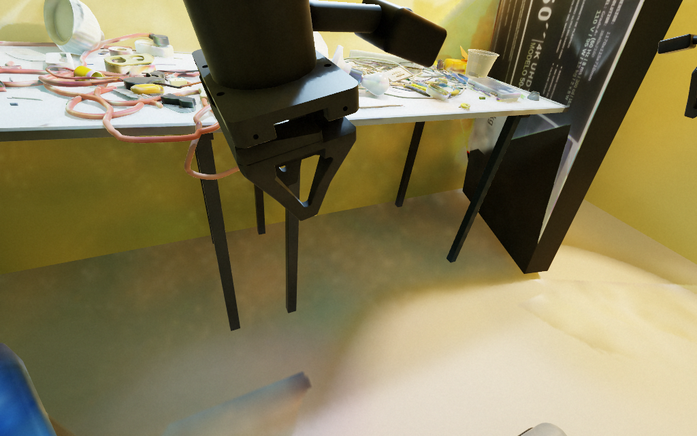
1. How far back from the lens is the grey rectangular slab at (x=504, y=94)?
961 millimetres
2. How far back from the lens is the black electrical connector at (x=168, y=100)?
617 millimetres
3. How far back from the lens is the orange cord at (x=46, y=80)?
588 millimetres
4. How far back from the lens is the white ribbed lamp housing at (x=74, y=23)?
722 millimetres
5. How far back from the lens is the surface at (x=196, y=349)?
1003 millimetres
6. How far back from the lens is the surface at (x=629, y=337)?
1244 millimetres
